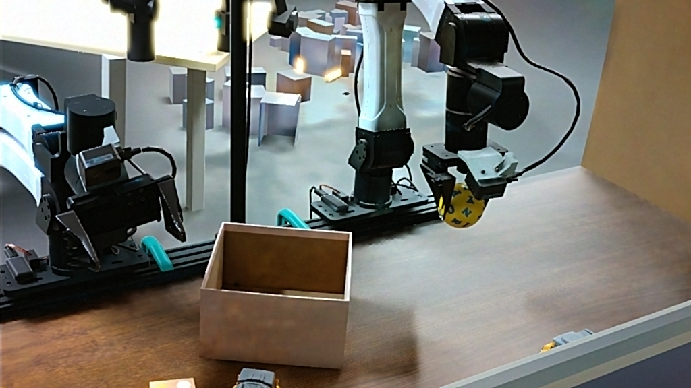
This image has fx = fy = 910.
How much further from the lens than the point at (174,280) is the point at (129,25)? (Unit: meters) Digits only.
0.9
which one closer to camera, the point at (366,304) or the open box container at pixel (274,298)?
open box container at pixel (274,298)
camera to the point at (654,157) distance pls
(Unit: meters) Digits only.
1.7
